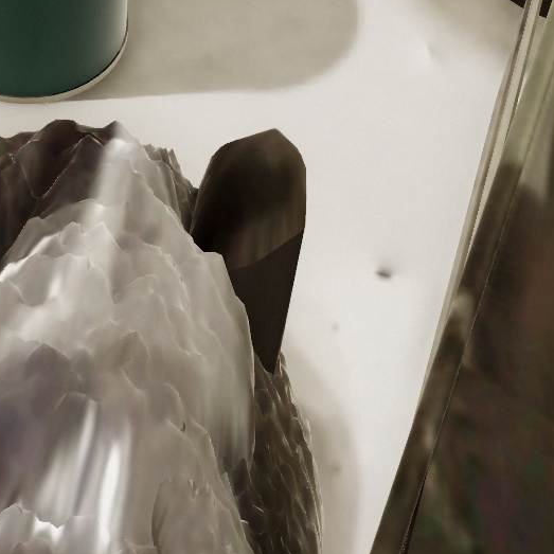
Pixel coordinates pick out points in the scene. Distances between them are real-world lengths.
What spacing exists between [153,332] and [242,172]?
60mm

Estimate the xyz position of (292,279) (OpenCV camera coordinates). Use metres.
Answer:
(0.004, 0.001, 0.462)

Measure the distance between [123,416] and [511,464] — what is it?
0.318 feet

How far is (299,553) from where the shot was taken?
0.435 m

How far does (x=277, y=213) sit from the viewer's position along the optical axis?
45.5 cm

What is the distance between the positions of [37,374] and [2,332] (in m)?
0.015

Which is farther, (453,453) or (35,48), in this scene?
(35,48)

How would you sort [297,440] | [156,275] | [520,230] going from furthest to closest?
[297,440], [156,275], [520,230]

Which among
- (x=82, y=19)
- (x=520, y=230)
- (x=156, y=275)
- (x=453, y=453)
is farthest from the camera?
(x=82, y=19)

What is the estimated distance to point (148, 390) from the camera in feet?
1.345

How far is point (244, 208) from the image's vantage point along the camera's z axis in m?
0.452

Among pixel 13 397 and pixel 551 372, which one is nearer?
pixel 551 372

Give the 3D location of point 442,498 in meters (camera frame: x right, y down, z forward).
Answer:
(0.034, 0.046, 0.354)

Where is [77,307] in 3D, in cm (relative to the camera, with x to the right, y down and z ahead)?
(-4.9, 0.7, 41.7)

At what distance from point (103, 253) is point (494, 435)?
0.114 meters

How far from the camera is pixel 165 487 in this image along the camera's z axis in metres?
0.405

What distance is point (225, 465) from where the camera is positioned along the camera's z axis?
0.425 m

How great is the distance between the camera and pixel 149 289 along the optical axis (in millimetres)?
420

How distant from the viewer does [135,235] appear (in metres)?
0.430

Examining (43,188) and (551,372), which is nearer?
(551,372)

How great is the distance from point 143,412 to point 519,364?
0.301 feet

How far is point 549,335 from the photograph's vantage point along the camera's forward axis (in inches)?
15.15
